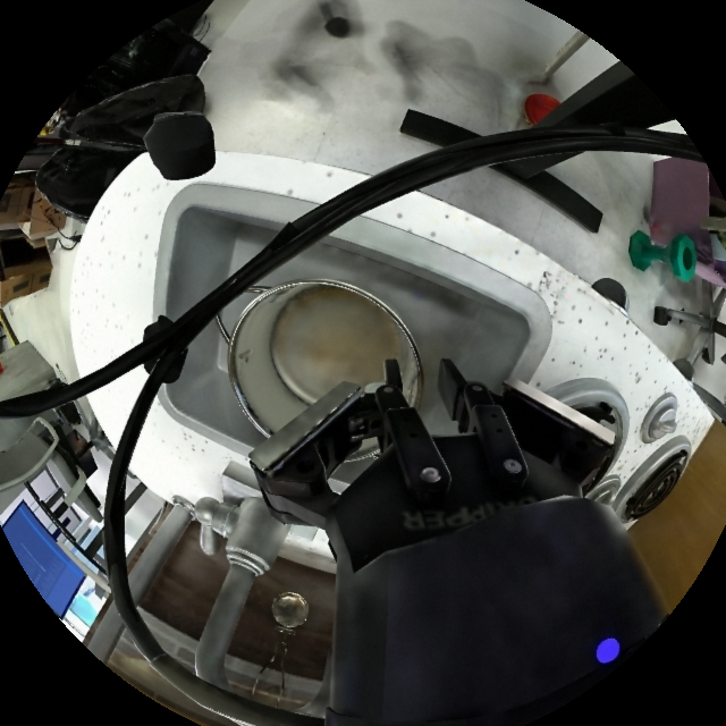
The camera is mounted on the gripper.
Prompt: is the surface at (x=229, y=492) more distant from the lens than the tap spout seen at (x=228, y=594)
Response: yes

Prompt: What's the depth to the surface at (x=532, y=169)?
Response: 42.2 cm

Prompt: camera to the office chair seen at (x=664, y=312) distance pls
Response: 50.6 cm

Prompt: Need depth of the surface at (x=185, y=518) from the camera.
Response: 23.9 cm

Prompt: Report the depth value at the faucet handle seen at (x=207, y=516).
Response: 16.6 cm

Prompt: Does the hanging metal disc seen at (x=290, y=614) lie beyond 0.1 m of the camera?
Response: yes

